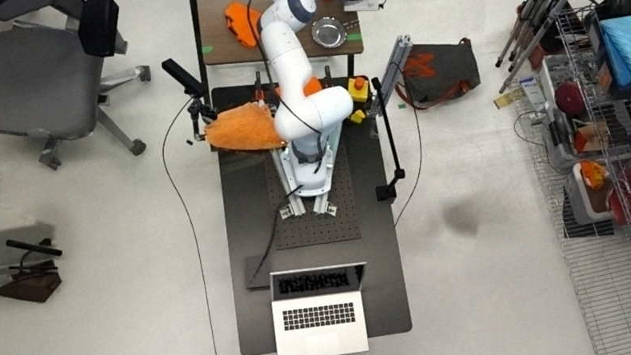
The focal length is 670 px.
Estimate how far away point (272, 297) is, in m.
2.234
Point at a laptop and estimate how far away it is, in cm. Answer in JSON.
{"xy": [322, 297], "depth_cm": 229.2}
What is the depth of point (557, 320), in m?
3.181
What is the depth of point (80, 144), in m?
3.122
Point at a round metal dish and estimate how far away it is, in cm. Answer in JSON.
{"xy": [334, 34], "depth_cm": 266.1}
